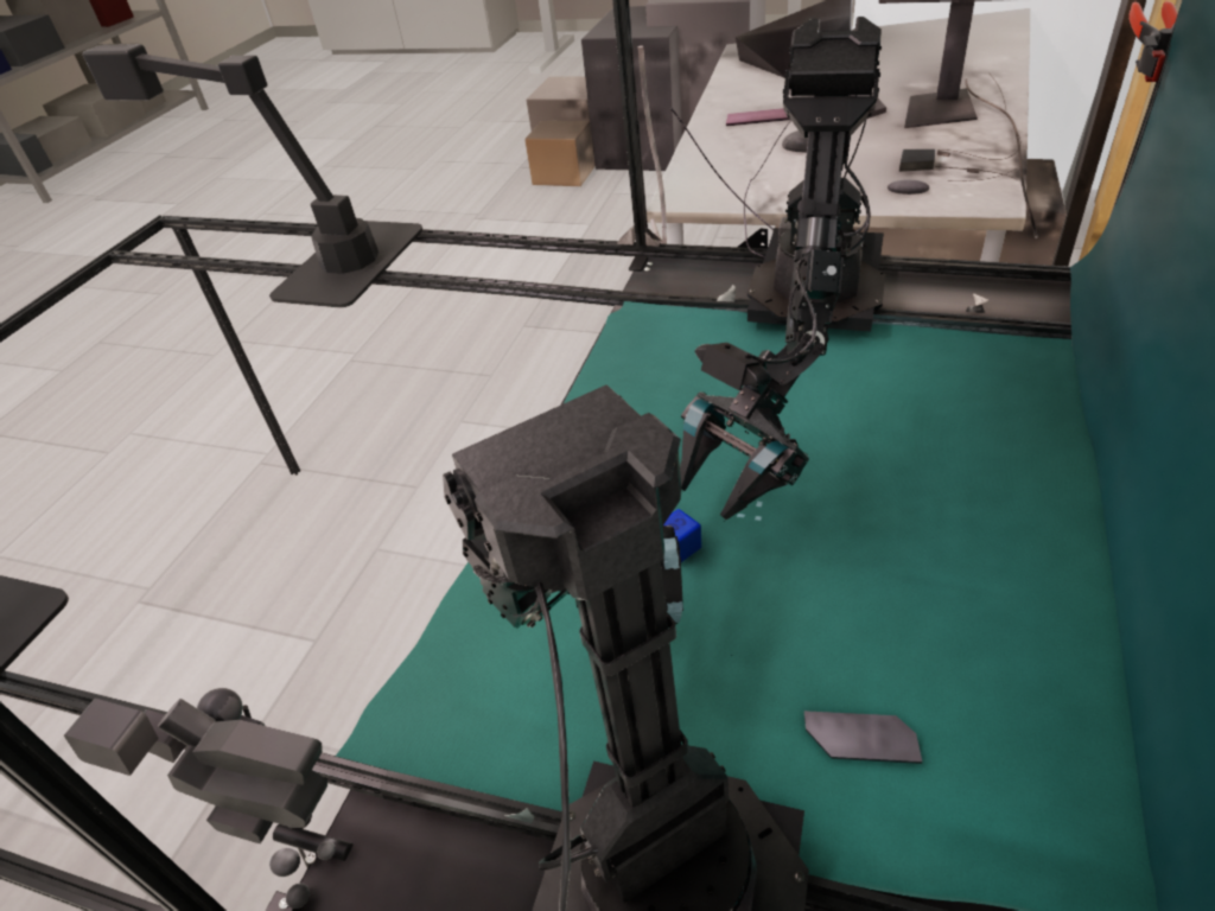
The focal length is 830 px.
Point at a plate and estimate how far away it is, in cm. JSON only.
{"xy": [891, 736], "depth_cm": 76.7}
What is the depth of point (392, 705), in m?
0.849
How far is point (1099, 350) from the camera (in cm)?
110.3
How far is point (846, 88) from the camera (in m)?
0.925
